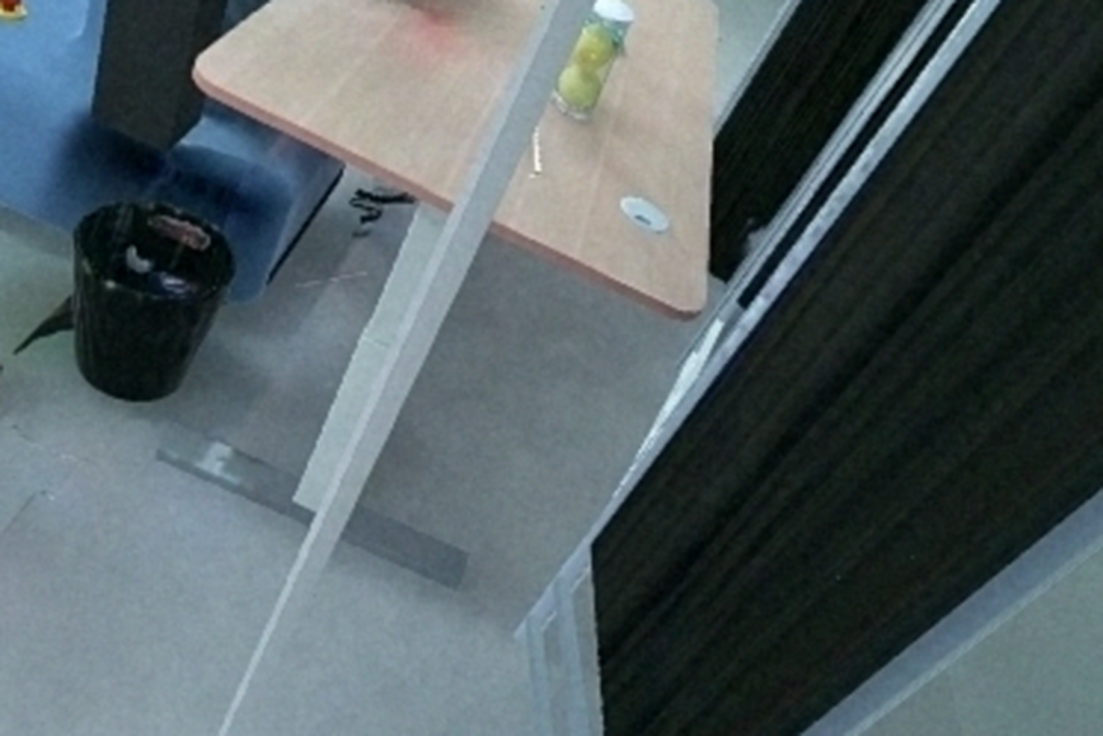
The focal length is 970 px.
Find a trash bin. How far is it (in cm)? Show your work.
Position in the image: (110, 338)
Endpoints: (153, 200), (153, 401)
Size in pixels = 401 - 200 = 201 px
Real size ≈ 34.6 cm
Depth = focal length · real size / size in pixels = 970 · 34.6 / 201 = 167.0 cm
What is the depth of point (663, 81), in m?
1.77
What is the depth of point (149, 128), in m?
1.65
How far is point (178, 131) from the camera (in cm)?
168.8
